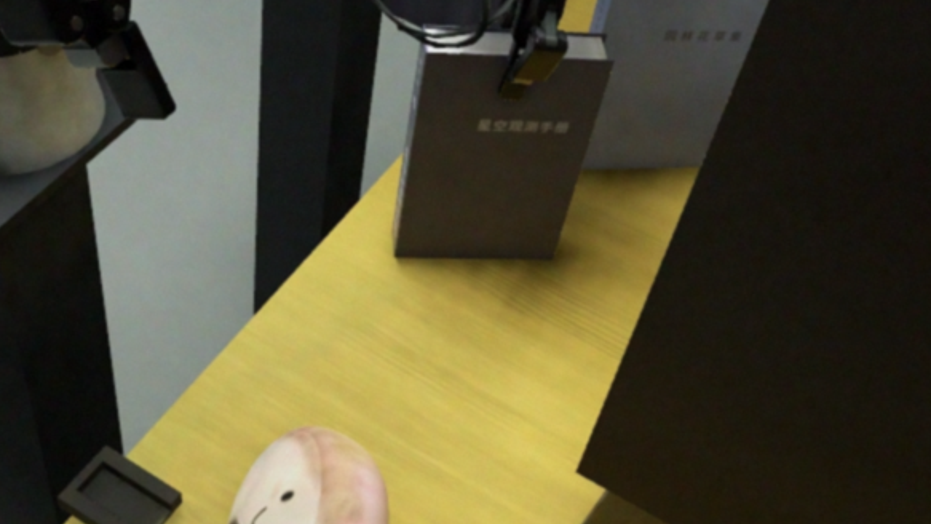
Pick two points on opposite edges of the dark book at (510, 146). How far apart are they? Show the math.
True size ~ 16.7 cm
Edges: (407, 131), (584, 158)
Size in the image = sqrt((584 - 407)**2 + (158 - 131)**2) = 179 px
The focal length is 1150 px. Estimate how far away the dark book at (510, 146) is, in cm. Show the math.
Distance from the camera = focal length * true size / size in the image = 1150 * 16.7 / 179 = 107.3 cm
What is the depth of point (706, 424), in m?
0.763
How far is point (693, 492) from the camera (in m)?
0.812
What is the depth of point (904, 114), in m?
0.557
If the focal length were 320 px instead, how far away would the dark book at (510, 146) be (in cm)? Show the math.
Distance from the camera = focal length * true size / size in the image = 320 * 16.7 / 179 = 29.9 cm
